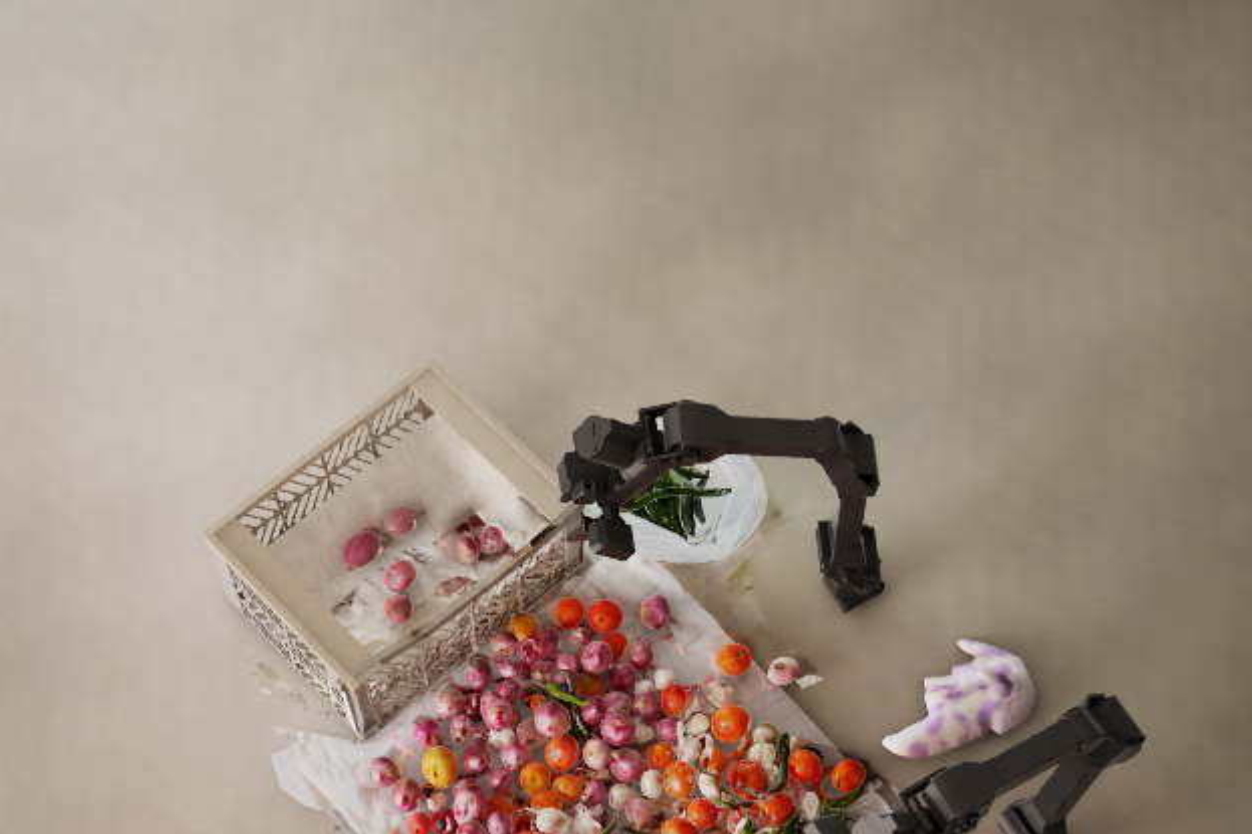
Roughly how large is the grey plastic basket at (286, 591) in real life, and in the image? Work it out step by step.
Real size ≈ 44.5 cm
Edge pixels: (273, 646), (522, 443)
Size in pixels = √((522 − 273)² + (646 − 443)²) = 321 px
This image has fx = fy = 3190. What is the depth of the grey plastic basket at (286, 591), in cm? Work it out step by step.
Distance = focal length × real size ÷ size in pixels = 3190 × 44.5 ÷ 321 = 442.2 cm
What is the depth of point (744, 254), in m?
4.71
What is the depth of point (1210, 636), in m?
4.42
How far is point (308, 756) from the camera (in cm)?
441.3
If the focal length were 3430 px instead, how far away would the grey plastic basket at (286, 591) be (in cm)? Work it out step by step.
Distance = focal length × real size ÷ size in pixels = 3430 × 44.5 ÷ 321 = 475.5 cm
